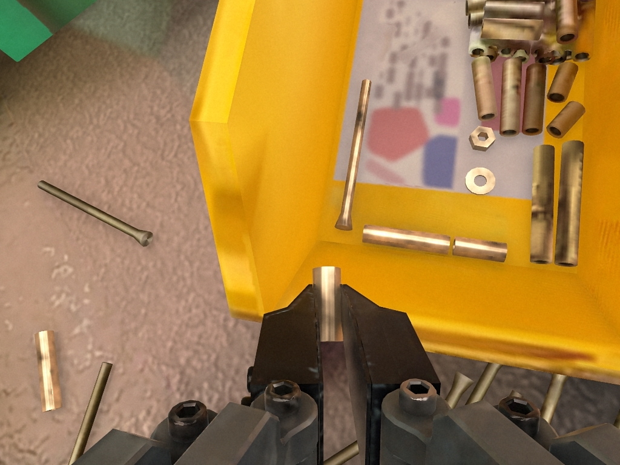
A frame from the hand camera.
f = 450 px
Estimate how far from the lens the long metal fastener located at (356, 148) is. Measure in cm. 21.2
Given the spot at pixel (613, 294) and the copper sleeve located at (385, 238), return the one closer to the camera. spot at pixel (613, 294)
Determine whether the metal sleeve located at (570, 209) is positioned at a distance of less than 11 centimeters from the camera. True or false? False.
Estimate the distance between the camera and the spot at pixel (475, 387). Measure in cm. 18.4
Is the spot at pixel (303, 399) nearer than 3 centimeters to the camera or not? True or false? False.
